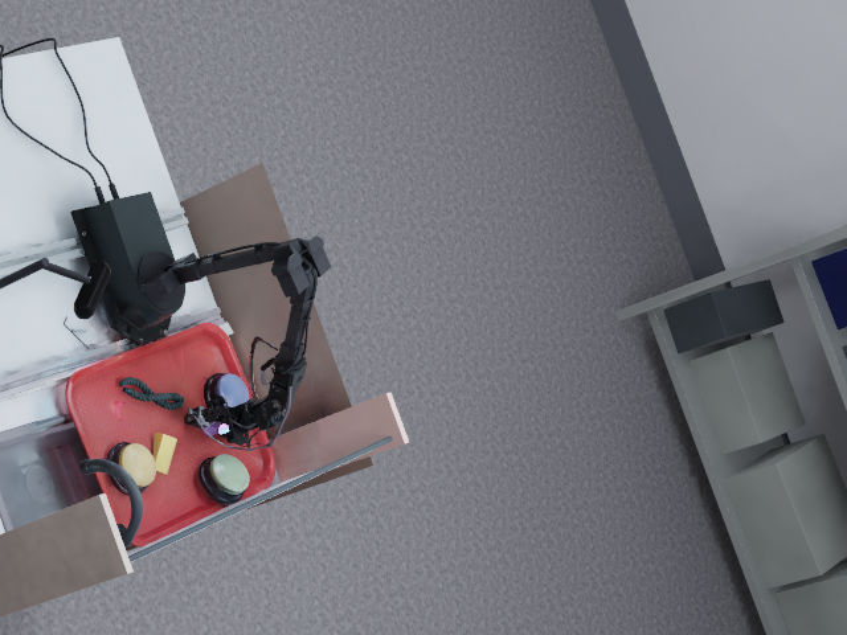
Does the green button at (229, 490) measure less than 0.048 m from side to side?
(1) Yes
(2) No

2

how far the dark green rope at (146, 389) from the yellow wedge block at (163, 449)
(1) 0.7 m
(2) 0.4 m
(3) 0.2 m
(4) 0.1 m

4

